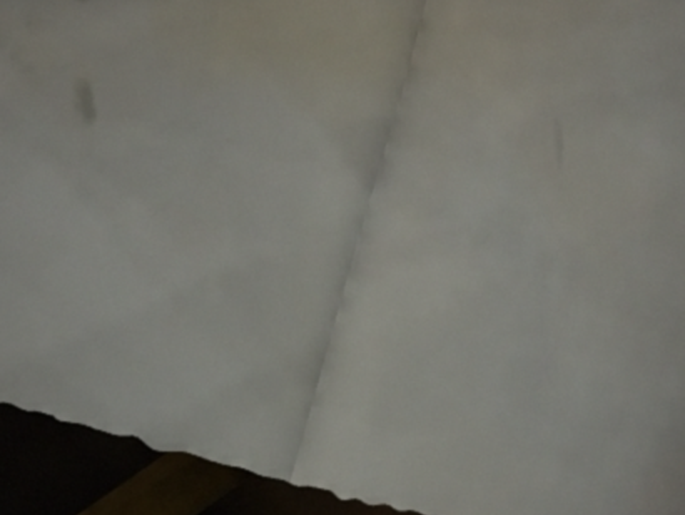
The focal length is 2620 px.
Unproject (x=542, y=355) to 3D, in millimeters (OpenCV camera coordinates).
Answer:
(15, 7, 197)

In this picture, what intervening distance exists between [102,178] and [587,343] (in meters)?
0.043

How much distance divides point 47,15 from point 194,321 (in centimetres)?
2.8

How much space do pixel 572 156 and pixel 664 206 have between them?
0.40 inches

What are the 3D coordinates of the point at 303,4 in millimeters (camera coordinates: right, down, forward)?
(-3, -21, 214)

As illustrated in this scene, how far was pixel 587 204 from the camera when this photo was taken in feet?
0.650

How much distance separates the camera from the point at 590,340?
195 mm

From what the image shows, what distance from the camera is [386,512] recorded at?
277 millimetres

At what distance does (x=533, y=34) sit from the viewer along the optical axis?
20.6 cm

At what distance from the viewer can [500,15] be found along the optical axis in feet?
0.684

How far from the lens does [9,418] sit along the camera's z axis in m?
0.261

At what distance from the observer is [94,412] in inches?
8.24

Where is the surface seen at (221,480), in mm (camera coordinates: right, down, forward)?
(-11, 20, 233)

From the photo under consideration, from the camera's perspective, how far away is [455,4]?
212mm

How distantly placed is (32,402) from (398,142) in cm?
3.6

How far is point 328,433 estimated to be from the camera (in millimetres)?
208

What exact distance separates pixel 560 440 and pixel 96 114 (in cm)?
4.8

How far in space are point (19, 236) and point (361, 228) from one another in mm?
27
